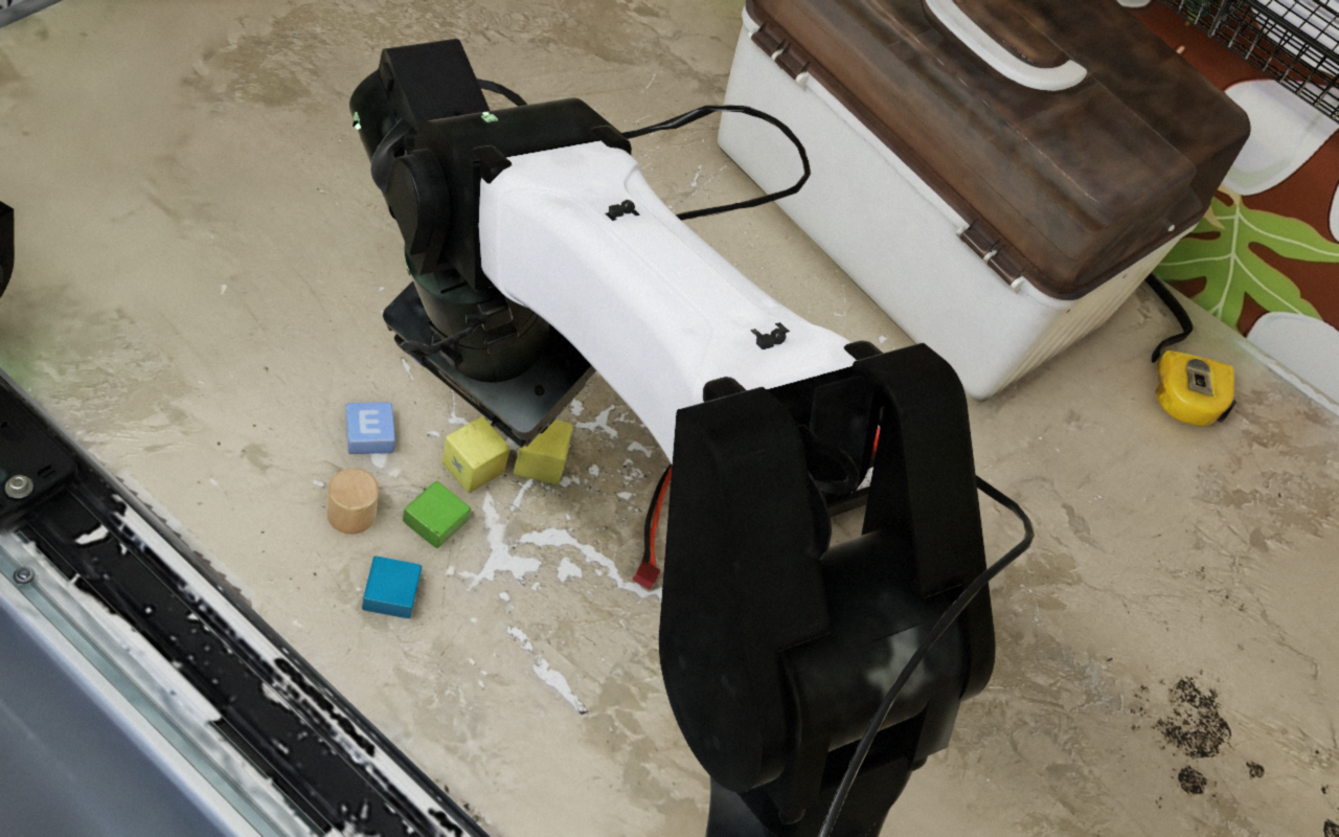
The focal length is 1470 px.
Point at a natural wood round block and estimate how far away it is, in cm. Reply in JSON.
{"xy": [357, 503], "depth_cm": 87.0}
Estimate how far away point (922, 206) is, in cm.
100.1
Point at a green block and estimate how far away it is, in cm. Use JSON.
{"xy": [445, 520], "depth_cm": 89.3}
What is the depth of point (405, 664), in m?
0.851
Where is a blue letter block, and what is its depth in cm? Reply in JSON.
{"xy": [371, 436], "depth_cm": 91.6}
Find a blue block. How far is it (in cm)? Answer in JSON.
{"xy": [384, 588], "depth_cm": 85.9}
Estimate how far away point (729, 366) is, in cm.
45.8
